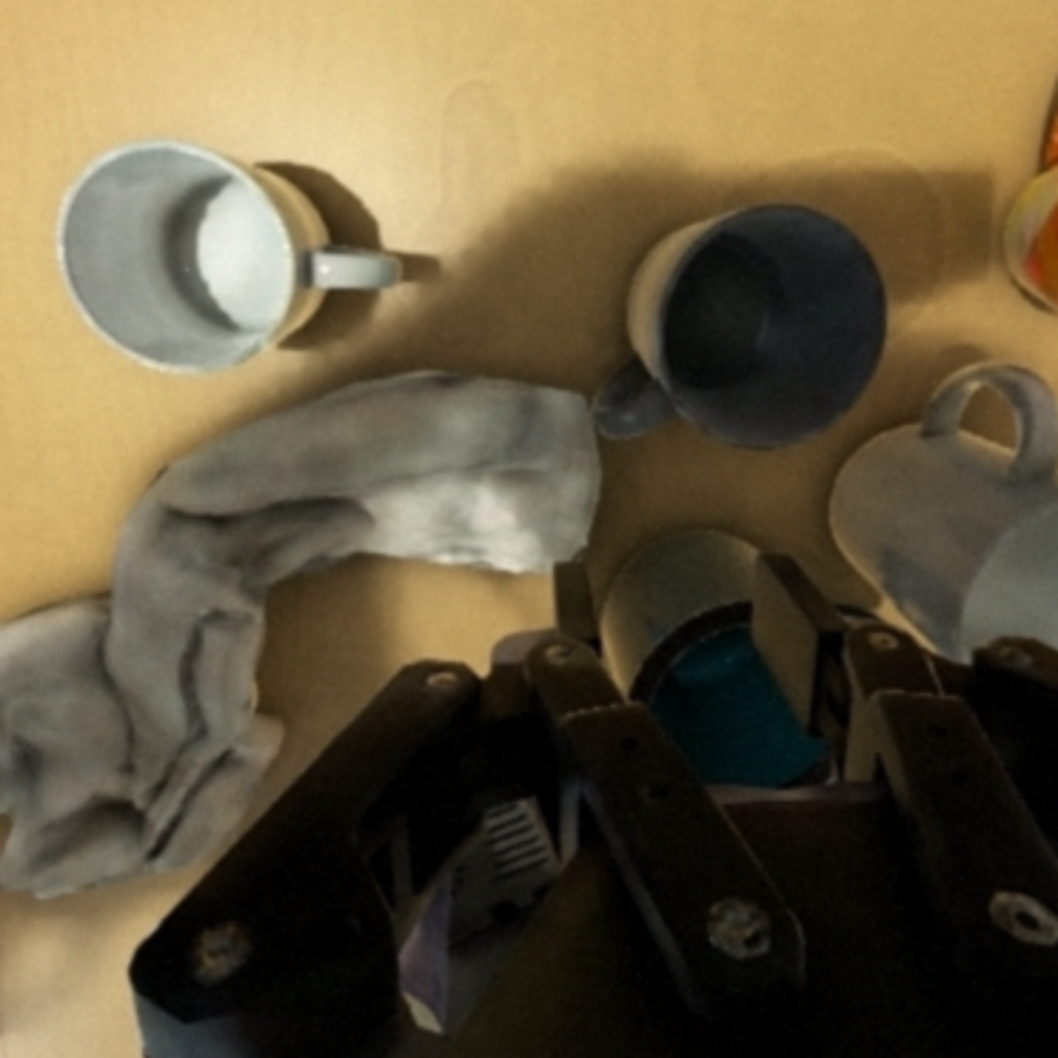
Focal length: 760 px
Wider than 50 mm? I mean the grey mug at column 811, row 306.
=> Yep.
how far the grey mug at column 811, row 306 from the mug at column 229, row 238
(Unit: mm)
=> A straight line from the grey mug at column 811, row 306 to the mug at column 229, row 238 would be 253 mm long.
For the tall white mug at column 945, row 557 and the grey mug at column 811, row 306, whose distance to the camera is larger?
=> Comparing the grey mug at column 811, row 306 and the tall white mug at column 945, row 557, the more distant object is the grey mug.
